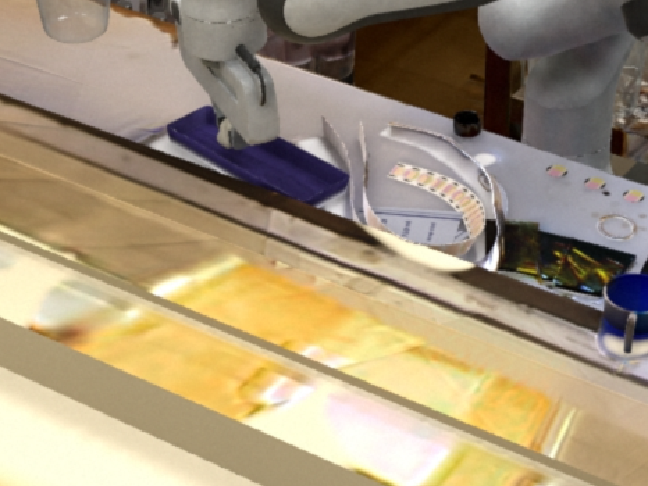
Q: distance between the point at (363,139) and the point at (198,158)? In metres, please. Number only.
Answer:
0.18
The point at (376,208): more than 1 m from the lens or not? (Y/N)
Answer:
Y
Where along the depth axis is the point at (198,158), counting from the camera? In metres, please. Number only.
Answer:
2.26
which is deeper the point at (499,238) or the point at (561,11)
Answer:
point at (561,11)
